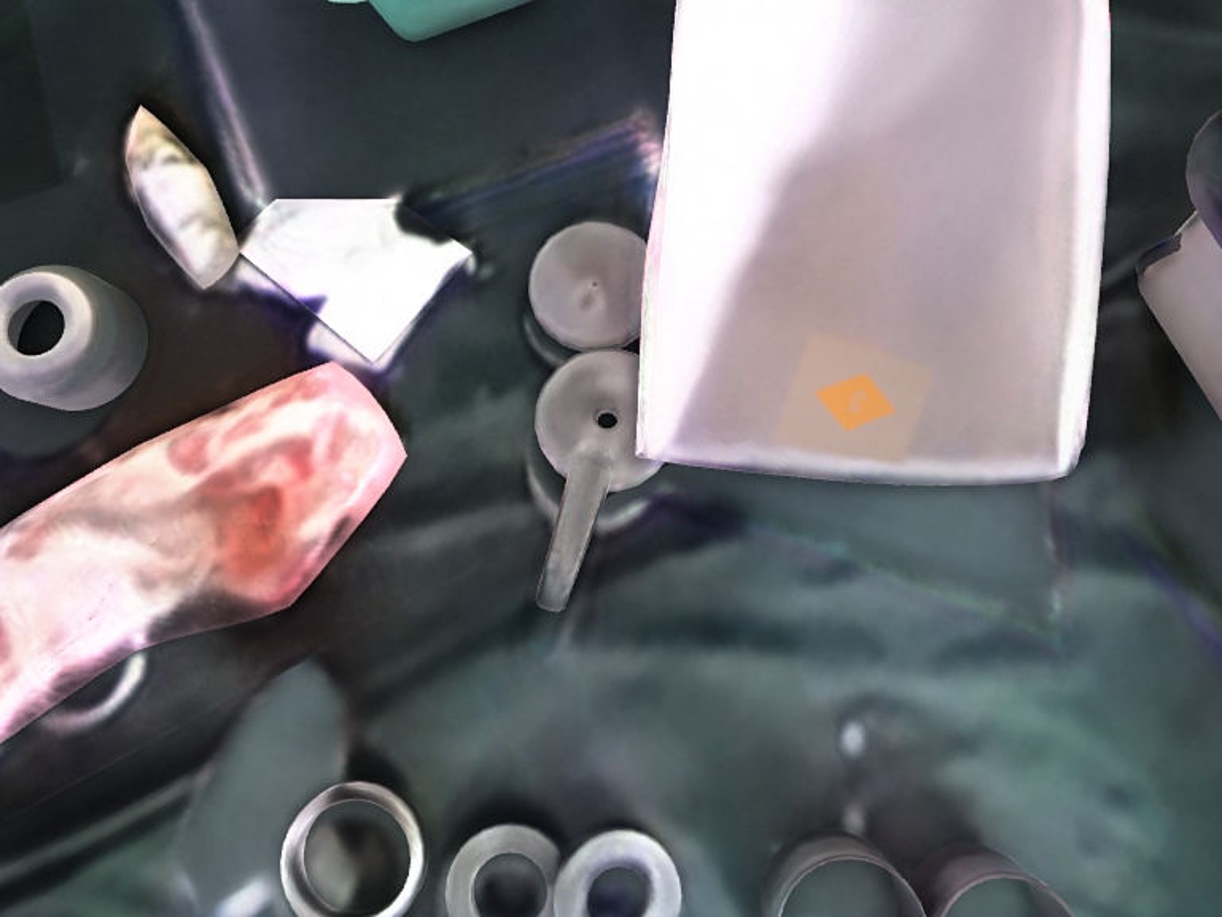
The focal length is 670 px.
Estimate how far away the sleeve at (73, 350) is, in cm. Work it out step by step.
Real size ≈ 6.9 cm
Edge pixels: (73, 267), (73, 410)
Size in the image = 410 − 267 = 143 px
Depth = focal length × real size ÷ size in the image = 670 × 6.9 ÷ 143 = 32.3 cm
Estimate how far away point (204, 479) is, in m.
0.322
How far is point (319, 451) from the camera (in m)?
0.329
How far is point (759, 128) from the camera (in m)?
0.329
